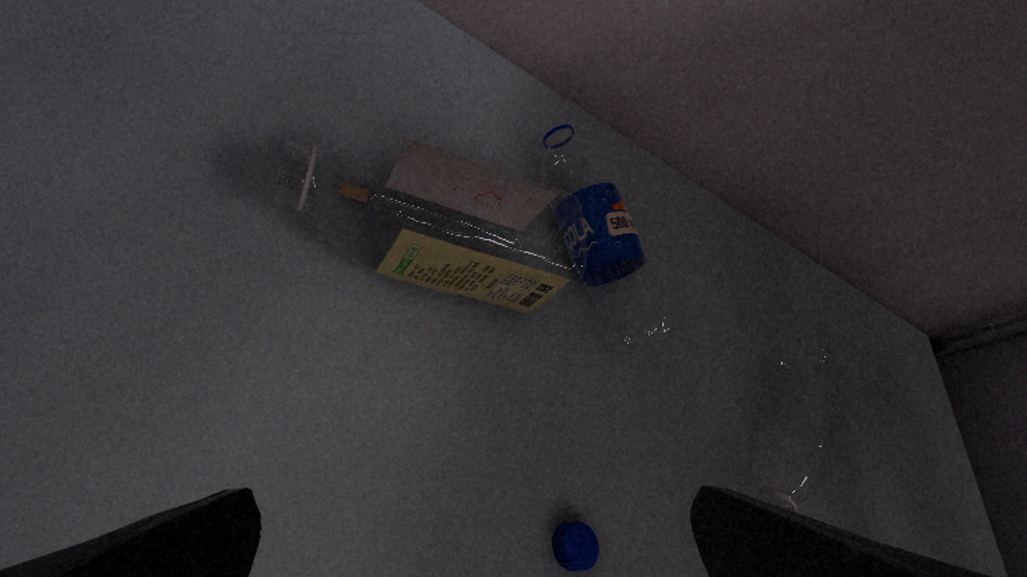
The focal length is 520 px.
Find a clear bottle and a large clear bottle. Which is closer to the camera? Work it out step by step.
Clear bottle: pixel (608, 266), depth ≈ 42.5 cm
Large clear bottle: pixel (438, 225), depth ≈ 31.7 cm
Comparison: 31.7 < 42.5
Answer: large clear bottle
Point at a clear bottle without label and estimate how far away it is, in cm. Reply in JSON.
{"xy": [788, 400], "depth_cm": 45.9}
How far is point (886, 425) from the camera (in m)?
0.608
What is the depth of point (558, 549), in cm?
34.0
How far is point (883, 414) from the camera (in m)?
0.616
